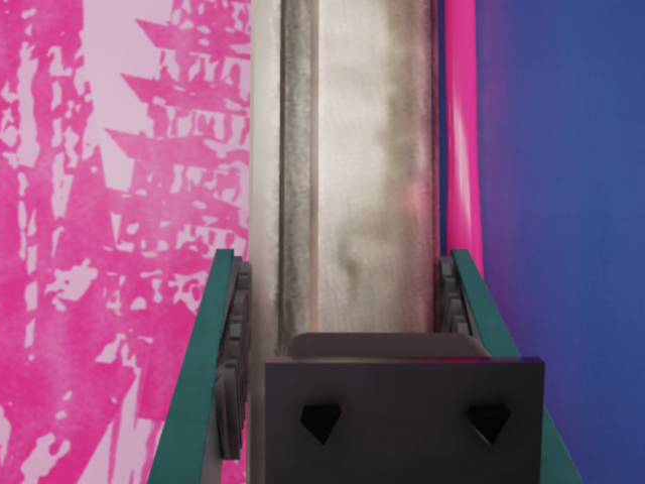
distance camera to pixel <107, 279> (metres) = 0.352
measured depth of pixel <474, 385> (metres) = 0.070
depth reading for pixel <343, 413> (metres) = 0.070
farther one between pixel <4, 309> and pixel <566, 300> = pixel <4, 309>
